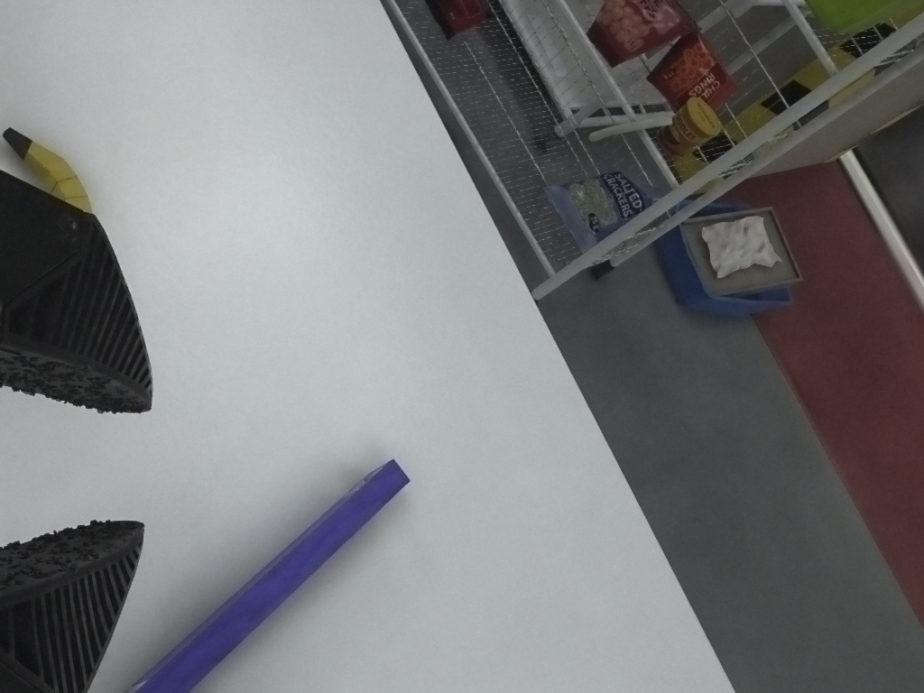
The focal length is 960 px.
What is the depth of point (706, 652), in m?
0.42
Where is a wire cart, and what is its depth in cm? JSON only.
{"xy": [829, 85], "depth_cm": 120.9}
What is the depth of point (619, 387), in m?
1.73
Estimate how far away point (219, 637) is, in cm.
27.9
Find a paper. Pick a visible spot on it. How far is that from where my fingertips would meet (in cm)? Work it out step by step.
Where the fingertips would meet: at (122, 467), depth ≈ 20.2 cm
Paper: at (725, 253), depth ≈ 195.3 cm
Ahead = object depth - fingertip depth = 195.3 - 20.2 = 175.1 cm
Right of the fingertips ≈ 60.8 cm
Down from the fingertips ≈ -21.5 cm
Total distance = sqrt(ahead^2 + right^2 + down^2) = sqrt(175.1^2 + 60.8^2 + (-21.5)^2) = 186.6 cm
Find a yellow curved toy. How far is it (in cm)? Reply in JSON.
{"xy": [52, 174], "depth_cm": 32.0}
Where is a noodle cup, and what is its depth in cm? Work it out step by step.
Position in the image: (673, 139)
Opposite edges: (666, 153), (710, 109)
Apparent size = sqrt((710 - 666)^2 + (153 - 109)^2) = 62 px
True size ≈ 9.2 cm
Distance from the camera = focal length * true size / apparent size = 960 * 9.2 / 62 = 142.5 cm
